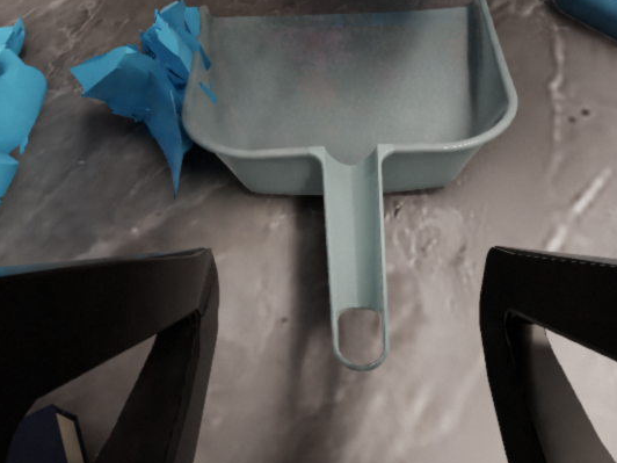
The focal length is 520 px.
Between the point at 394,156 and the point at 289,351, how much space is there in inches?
2.82

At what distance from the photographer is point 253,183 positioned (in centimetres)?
18.5

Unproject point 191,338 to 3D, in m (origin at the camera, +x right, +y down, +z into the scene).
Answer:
(-0.019, 0.017, 0.083)

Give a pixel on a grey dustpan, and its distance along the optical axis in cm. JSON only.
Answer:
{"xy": [332, 86], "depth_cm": 22.0}

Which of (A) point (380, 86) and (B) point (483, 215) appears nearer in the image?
(B) point (483, 215)

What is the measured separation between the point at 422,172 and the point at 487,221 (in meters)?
0.03

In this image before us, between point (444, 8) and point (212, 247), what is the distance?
6.31 inches

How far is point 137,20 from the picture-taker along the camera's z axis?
10.04 inches

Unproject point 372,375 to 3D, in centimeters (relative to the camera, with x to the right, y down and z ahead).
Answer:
(2.0, 4.4, 15.5)

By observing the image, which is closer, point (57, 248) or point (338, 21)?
point (57, 248)

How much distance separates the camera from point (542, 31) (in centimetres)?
23.4

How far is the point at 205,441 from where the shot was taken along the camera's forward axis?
148 millimetres

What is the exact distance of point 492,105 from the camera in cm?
18.8

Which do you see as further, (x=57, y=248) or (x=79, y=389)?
(x=57, y=248)

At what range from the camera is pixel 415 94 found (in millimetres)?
215

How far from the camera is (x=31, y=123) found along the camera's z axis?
0.22m

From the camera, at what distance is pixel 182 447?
7.3 cm

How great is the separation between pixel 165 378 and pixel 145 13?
0.748ft

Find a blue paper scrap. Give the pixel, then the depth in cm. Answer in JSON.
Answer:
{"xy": [131, 84], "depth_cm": 17.5}
